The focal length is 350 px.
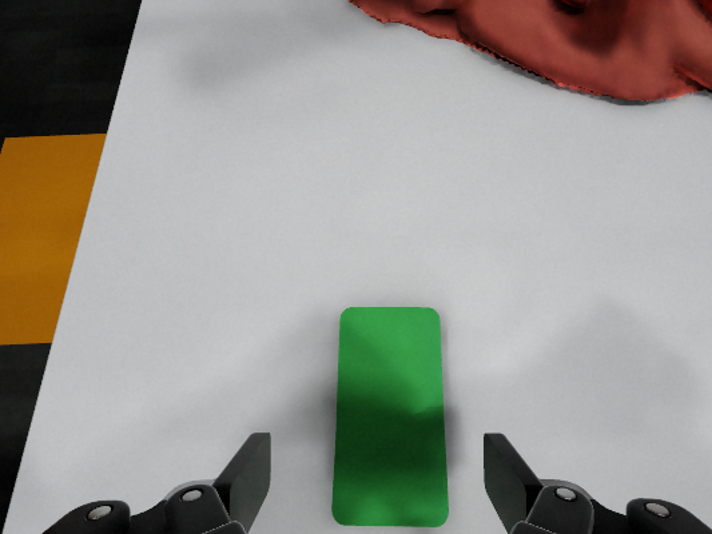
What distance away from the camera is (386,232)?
0.740ft

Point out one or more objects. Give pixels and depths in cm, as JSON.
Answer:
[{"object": "green block", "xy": [396, 451], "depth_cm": 17.1}]

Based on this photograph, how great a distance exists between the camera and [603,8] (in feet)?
0.856

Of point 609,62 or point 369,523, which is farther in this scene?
point 609,62

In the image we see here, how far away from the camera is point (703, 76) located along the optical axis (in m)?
0.224

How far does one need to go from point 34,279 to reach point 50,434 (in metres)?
1.095

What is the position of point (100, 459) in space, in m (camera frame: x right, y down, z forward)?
(-0.138, 0.105, 0.202)

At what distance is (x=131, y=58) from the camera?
28.4 centimetres

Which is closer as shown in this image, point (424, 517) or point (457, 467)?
point (424, 517)

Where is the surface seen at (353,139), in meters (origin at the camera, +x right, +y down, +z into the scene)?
(-0.001, -0.089, 0.247)

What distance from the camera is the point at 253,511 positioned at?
0.116 metres

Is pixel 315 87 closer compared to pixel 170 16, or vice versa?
pixel 315 87

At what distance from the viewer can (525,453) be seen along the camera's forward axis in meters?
0.183

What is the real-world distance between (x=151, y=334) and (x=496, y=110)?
270 millimetres

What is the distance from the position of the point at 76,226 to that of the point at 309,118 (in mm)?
1125

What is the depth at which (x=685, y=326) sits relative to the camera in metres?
0.194

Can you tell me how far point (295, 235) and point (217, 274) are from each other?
2.14 inches

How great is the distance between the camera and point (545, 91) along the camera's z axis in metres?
0.246
